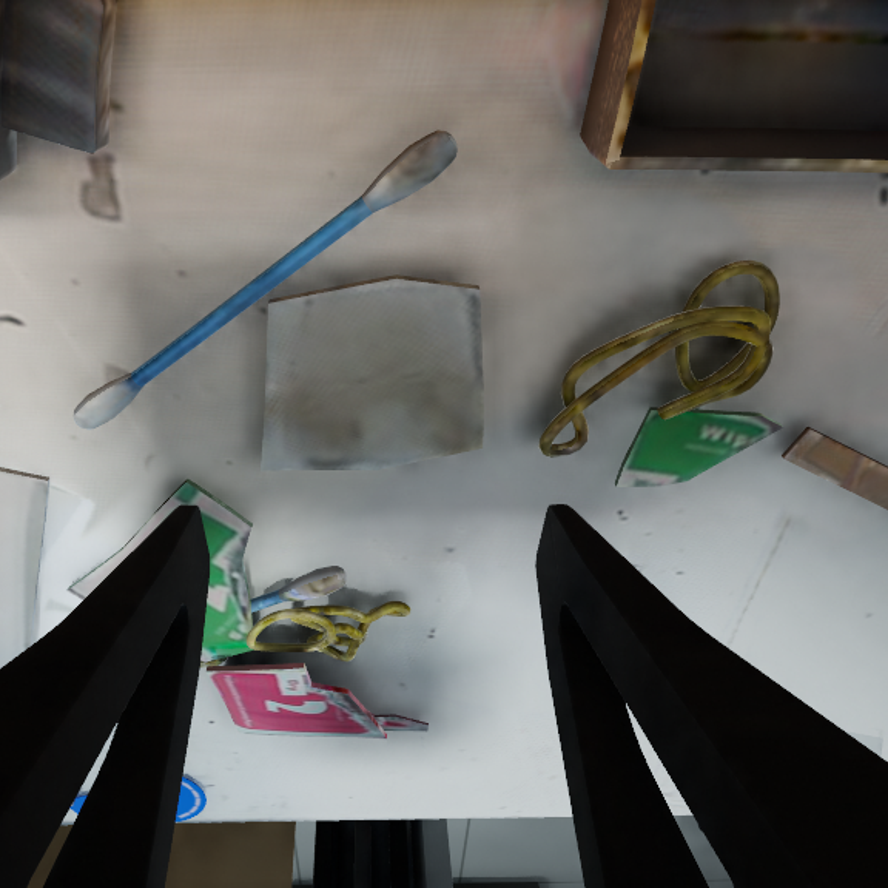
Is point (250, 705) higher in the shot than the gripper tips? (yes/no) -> No.
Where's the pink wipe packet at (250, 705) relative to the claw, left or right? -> It's left for the pink wipe packet at (250, 705).
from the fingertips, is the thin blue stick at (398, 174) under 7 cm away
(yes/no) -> Yes
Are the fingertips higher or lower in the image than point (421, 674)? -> In the image, the fingertips appear higher than point (421, 674).
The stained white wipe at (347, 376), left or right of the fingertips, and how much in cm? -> Approximately 0.4 cm left.
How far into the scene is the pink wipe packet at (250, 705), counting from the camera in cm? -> Roughly 17.6 cm from the viewpoint.
